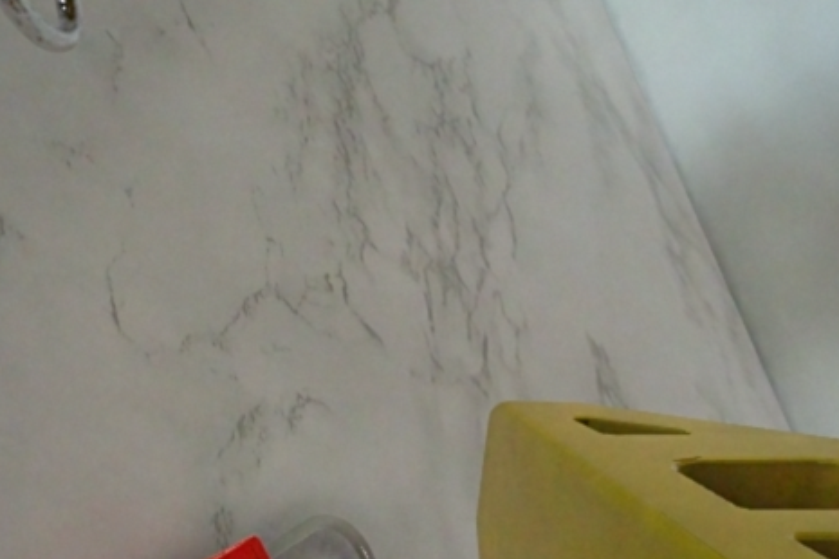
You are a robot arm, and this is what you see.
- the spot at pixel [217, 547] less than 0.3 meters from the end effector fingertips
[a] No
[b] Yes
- b
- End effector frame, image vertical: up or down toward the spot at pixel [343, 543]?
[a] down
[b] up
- a
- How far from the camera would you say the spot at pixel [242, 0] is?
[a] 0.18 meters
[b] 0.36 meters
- b
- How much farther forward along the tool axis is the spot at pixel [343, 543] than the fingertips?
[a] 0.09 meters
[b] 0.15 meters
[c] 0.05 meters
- b
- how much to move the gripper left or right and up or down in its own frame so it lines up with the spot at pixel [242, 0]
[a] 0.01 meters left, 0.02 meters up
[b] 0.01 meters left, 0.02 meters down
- b
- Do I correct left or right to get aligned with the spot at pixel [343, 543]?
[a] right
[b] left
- a
